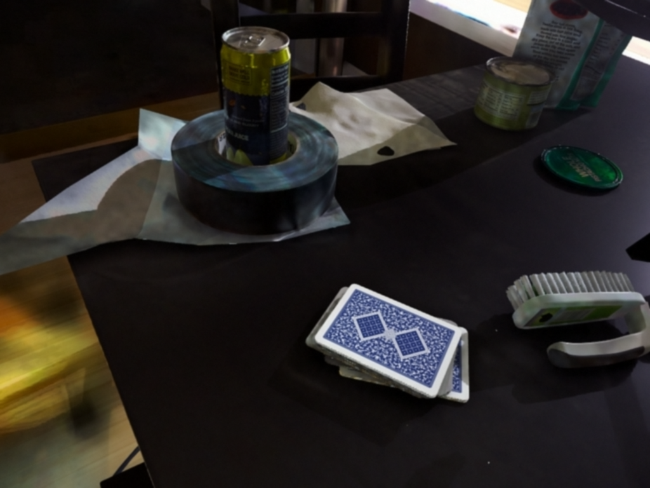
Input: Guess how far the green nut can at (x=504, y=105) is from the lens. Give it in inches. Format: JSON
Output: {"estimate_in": 24.4}
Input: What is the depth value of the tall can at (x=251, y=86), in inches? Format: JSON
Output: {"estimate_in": 15.9}
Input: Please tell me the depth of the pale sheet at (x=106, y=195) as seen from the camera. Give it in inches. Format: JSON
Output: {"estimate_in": 17.7}
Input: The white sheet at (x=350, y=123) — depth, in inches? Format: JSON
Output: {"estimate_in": 23.9}
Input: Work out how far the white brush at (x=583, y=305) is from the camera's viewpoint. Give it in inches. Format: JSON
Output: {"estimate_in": 14.3}
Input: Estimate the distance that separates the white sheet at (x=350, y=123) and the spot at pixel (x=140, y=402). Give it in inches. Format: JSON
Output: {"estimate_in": 16.1}
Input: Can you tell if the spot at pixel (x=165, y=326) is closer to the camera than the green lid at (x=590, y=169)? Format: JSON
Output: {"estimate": true}
